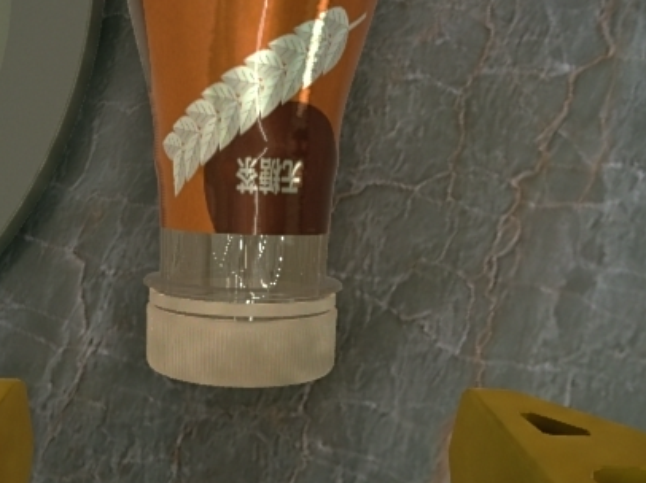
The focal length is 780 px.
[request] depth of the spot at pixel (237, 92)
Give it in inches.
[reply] ~5 inches
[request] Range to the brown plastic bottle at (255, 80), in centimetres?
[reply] ~13 centimetres
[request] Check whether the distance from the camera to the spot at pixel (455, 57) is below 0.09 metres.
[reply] no
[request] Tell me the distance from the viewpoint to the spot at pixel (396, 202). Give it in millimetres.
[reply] ~172 millimetres
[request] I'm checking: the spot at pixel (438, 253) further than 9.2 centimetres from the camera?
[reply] yes
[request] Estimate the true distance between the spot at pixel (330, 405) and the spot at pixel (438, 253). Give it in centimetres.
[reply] ~4 centimetres
